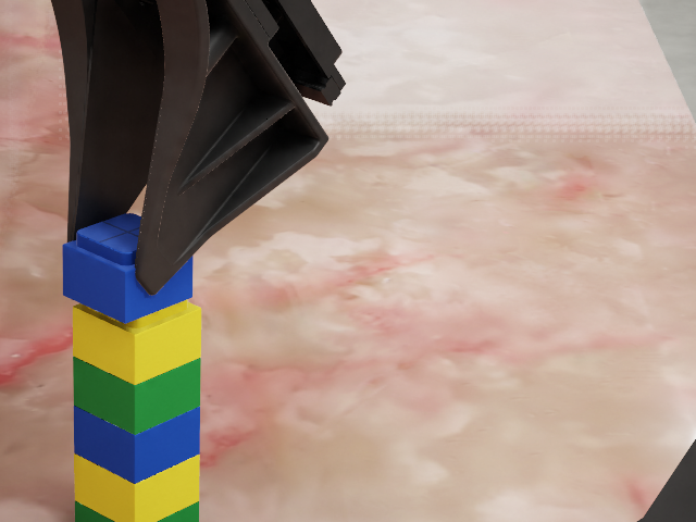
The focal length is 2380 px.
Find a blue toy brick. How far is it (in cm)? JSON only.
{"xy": [103, 266], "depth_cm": 79.9}
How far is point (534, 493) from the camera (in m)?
0.908
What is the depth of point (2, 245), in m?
1.109
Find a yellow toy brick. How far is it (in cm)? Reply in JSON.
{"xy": [122, 353], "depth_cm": 81.1}
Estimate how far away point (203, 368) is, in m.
0.997
